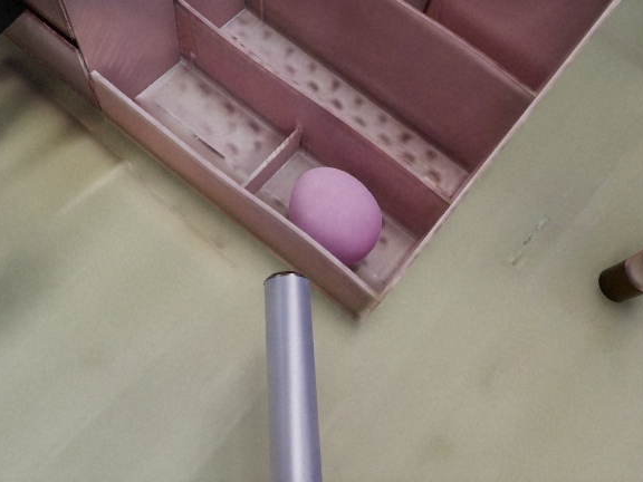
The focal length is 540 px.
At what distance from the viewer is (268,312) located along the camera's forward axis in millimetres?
152

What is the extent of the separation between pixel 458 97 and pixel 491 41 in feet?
0.197

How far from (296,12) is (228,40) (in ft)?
0.186

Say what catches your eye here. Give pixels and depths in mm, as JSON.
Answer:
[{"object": "silver cylinder", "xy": [295, 321], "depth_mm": 149}]

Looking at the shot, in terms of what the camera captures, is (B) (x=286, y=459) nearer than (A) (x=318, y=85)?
Yes

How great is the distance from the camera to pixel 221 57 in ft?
0.848

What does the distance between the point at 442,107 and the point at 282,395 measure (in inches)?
7.05

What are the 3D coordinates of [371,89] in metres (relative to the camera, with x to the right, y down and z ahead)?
(0.027, -0.081, 0.290)

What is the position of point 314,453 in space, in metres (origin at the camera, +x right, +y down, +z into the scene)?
(-0.002, 0.054, 0.137)

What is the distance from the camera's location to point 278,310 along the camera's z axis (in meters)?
0.150

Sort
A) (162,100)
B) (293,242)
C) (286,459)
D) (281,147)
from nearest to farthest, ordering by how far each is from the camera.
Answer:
(286,459), (293,242), (281,147), (162,100)

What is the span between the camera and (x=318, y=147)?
26.5cm

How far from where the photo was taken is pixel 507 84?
23.3cm

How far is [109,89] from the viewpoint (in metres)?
0.235

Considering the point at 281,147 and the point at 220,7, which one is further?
the point at 220,7

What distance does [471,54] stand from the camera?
9.21 inches

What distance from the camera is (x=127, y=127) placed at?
25.8 centimetres

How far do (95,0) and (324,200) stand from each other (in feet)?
0.391
